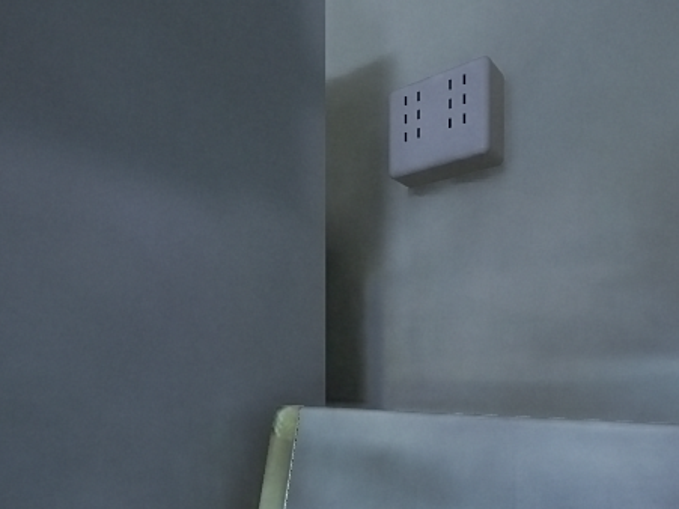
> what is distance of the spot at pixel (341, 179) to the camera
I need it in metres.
0.603 metres
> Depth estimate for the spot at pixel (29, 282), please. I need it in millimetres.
246 millimetres
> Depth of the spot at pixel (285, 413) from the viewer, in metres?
0.321 metres
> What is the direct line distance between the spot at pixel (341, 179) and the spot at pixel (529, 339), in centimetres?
26.0 centimetres
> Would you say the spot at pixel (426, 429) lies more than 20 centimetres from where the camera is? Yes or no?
Yes
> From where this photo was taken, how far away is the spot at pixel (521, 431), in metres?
0.242 metres
